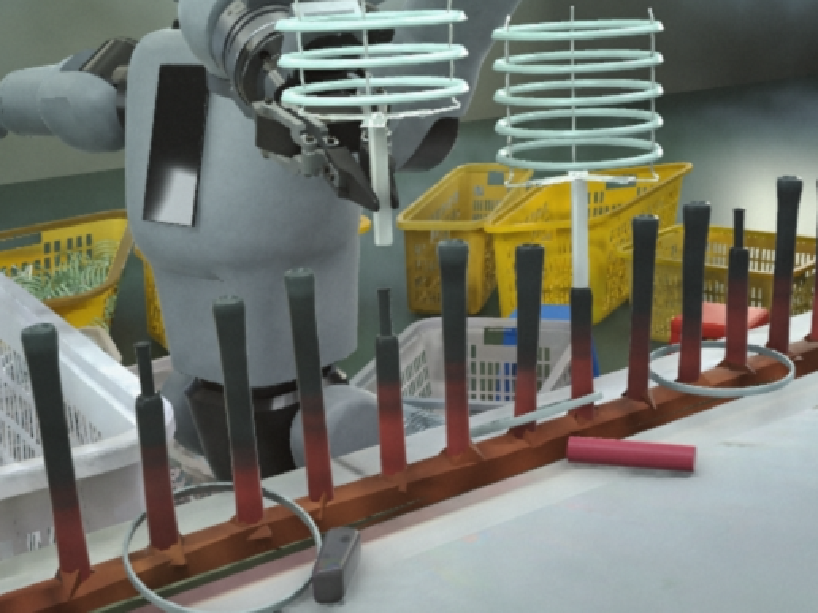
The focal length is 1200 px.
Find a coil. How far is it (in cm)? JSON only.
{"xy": [452, 91], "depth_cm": 66.8}
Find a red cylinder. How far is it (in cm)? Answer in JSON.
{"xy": [590, 452], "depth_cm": 79.5}
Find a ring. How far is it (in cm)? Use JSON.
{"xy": [768, 390], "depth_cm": 86.3}
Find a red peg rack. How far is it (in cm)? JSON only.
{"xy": [479, 463], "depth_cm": 78.3}
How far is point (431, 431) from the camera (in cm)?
91.0
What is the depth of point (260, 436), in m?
1.30
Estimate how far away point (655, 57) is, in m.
0.75
